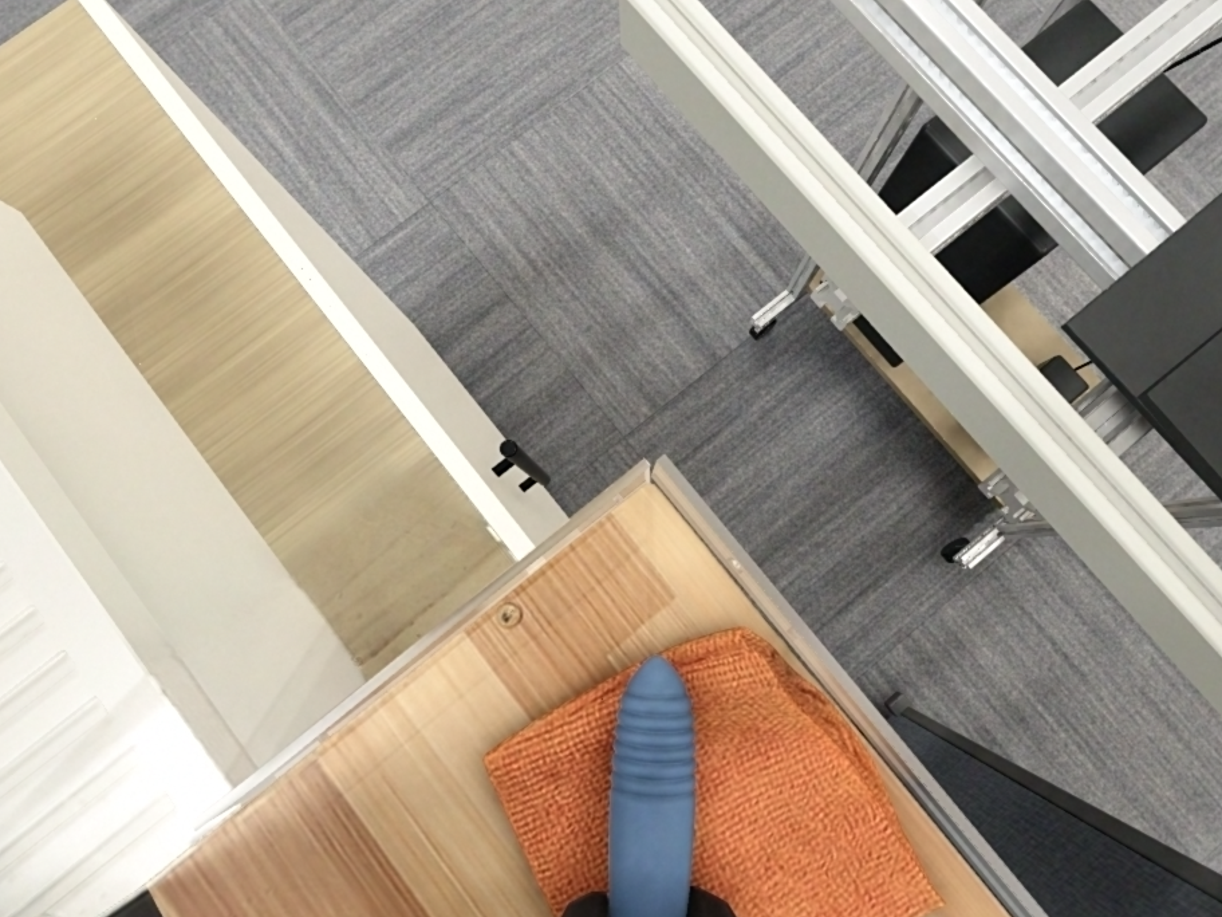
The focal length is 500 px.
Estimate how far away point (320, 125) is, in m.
0.828
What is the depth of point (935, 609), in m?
0.753
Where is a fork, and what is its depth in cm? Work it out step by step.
Position in the image: (650, 916)
Opposite edges: (608, 841), (693, 843)
Span in the image = √((693 - 608)² + (843 - 841)²) = 85 px
Real span ≈ 2.2 cm
Depth = focal length · real span / span in the image = 500 · 2.2 / 85 = 12.9 cm
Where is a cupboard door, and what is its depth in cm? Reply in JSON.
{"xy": [499, 475], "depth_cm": 35.3}
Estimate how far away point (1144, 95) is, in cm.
44.9
